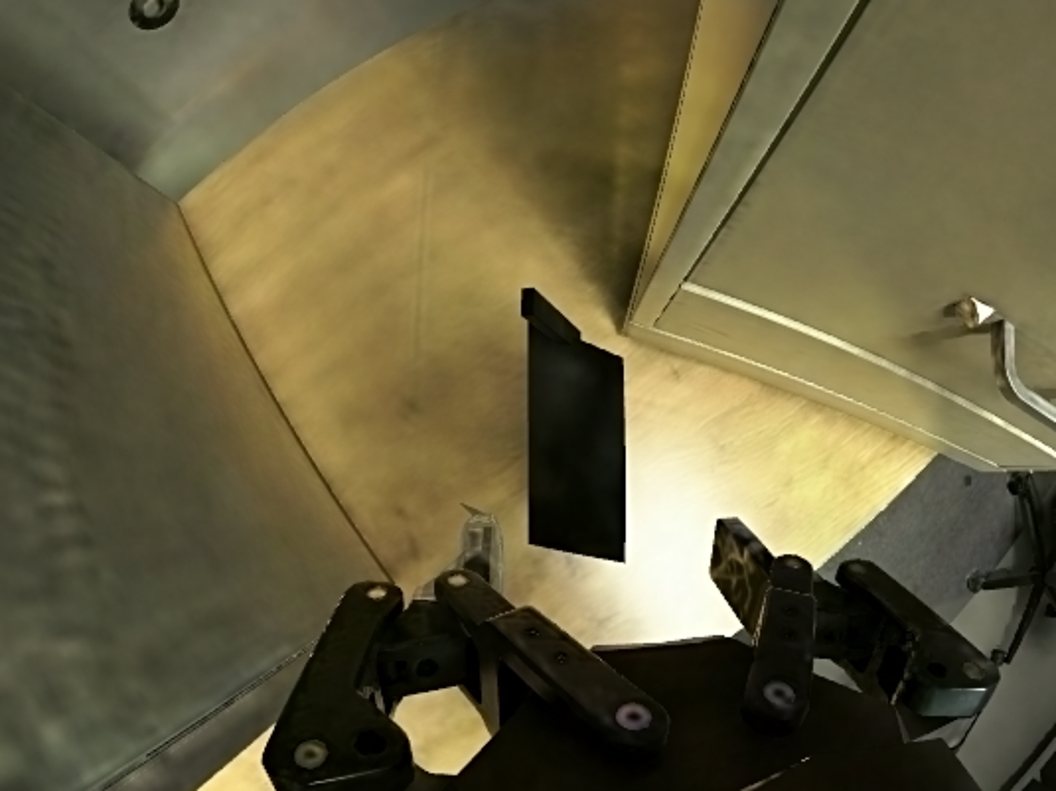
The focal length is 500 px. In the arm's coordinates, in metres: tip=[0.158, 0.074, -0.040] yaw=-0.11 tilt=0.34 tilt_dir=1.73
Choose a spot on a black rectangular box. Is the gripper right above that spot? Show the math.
Black rectangular box: at (581, 421)
Where the gripper would land: (589, 515)
Gap right in the picture ≈ -0.004 m
Gap up in the picture ≈ 0.042 m
Picture right, in the arm's axes = (cos(yaw), sin(yaw)) = (cos(-0.11), sin(-0.11)) = (0.994, -0.110)
Picture up, in the arm's axes = (-sin(yaw), cos(yaw)) = (0.110, 0.994)
Move = gap right · picture right + gap up · picture up = -0.004 · (0.994, -0.110) + 0.042 · (0.110, 0.994) = (0.001, 0.042) m
Goal = tip + move = (0.158, 0.074) + (0.001, 0.042) = (0.159, 0.116) m
Distance to move = √(0.001² + 0.042²) = 0.042 m
Lined up (within 0.02 m)? 0.042 ≥ 0.02, so no
